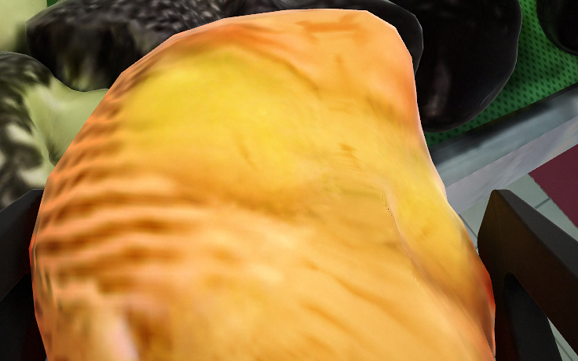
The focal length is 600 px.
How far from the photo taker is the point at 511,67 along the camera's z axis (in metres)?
0.296

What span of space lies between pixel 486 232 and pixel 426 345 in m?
0.044

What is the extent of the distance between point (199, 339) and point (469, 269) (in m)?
0.046

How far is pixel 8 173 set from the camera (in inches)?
6.95

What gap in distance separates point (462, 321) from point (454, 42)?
0.708 ft

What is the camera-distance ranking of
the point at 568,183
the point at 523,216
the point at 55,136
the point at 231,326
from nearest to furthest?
the point at 231,326
the point at 523,216
the point at 55,136
the point at 568,183

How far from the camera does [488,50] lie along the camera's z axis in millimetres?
281

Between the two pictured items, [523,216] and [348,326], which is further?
[523,216]

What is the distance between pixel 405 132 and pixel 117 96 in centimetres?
4.8

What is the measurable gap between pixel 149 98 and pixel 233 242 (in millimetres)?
26

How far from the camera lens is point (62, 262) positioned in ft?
0.267

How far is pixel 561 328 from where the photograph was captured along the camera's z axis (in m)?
0.082

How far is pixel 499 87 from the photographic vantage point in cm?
29.8

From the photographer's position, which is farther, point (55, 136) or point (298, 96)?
point (55, 136)

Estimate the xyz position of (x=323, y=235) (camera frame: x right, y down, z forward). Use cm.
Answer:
(0.4, 0.7, 7.9)

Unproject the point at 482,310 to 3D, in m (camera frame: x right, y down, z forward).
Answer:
(0.030, 0.020, 0.093)

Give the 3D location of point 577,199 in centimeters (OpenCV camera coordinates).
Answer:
(86.6, 5.8, 181.2)

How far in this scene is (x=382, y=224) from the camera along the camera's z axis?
0.080m

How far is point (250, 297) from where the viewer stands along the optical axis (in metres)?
0.073

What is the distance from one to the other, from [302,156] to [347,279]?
0.019 metres

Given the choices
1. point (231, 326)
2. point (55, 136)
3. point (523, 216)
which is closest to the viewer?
point (231, 326)

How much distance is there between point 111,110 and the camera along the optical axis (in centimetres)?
9.1

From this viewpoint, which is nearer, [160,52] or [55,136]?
[160,52]
